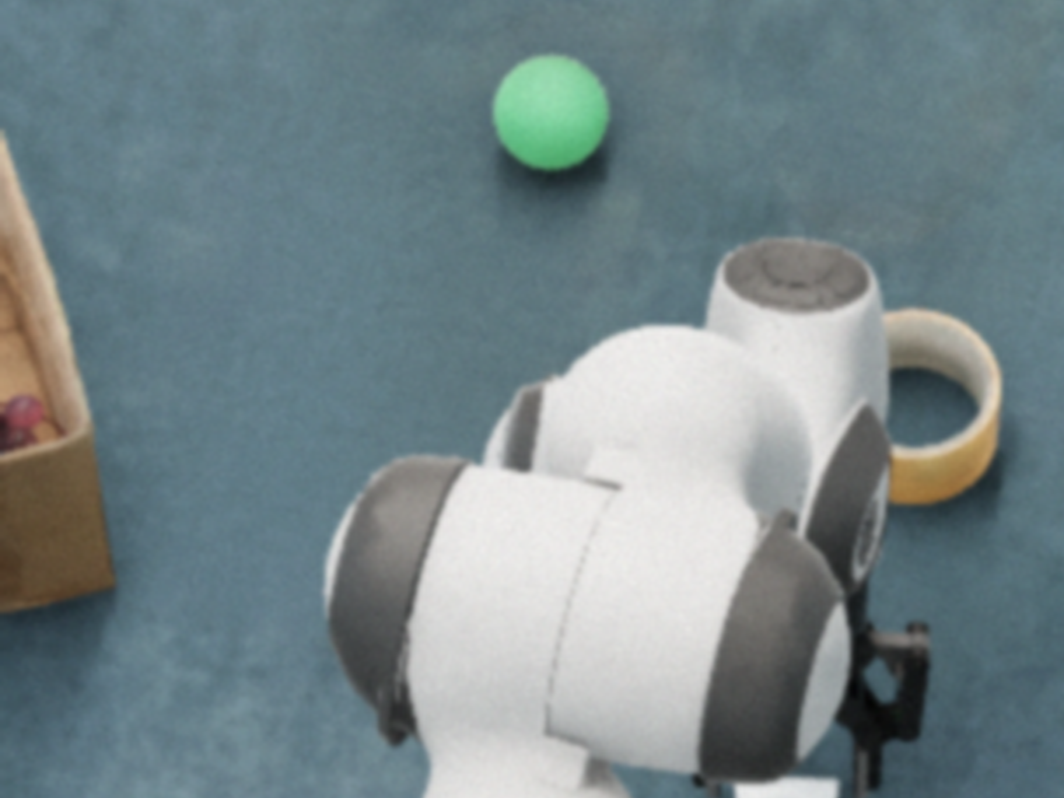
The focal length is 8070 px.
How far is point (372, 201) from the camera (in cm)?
420.9
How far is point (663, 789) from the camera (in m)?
4.050
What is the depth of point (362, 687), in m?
3.337
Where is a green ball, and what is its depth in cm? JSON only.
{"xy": [540, 120], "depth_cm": 417.7}
